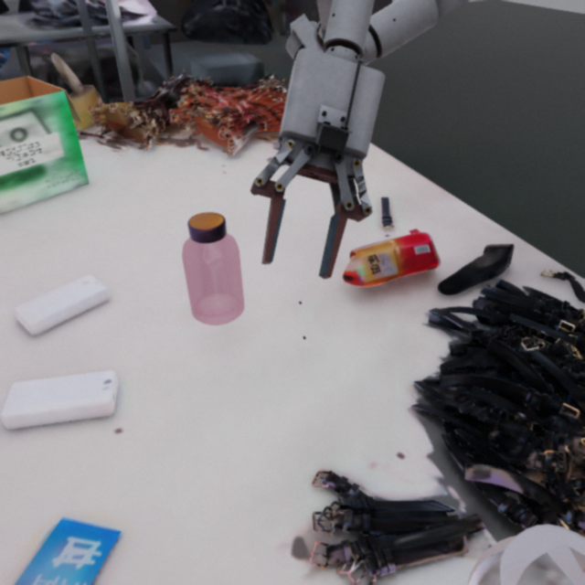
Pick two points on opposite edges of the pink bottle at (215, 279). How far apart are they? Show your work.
True size ≈ 9.4 cm
Edges: (186, 282), (242, 277)
Apparent size = √((242 − 186)² + (282 − 277)²) = 56 px
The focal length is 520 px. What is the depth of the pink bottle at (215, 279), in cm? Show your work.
Depth = focal length × true size / apparent size = 520 × 9.4 / 56 = 87.3 cm
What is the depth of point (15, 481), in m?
0.666
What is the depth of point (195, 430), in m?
0.725
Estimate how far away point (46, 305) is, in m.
0.921
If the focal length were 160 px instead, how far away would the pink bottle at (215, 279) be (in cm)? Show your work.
Depth = focal length × true size / apparent size = 160 × 9.4 / 56 = 26.9 cm
